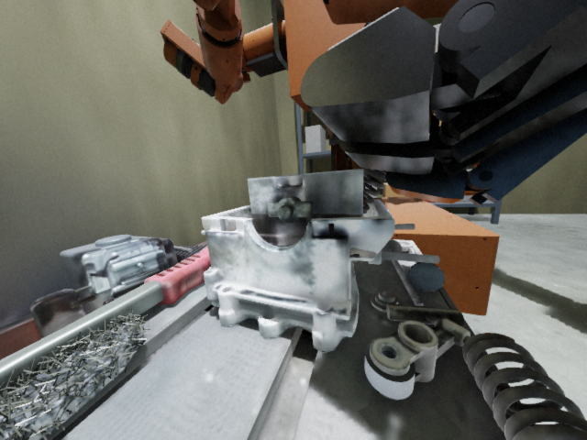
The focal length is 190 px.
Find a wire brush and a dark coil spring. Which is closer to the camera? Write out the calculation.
Wire brush: at (54, 393), depth: about 8.1 cm
Dark coil spring: at (525, 427), depth: about 5.6 cm
Comparison: 5.6 < 8.1
Closer: dark coil spring
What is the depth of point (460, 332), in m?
0.09
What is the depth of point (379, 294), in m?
0.14
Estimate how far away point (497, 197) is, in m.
0.08
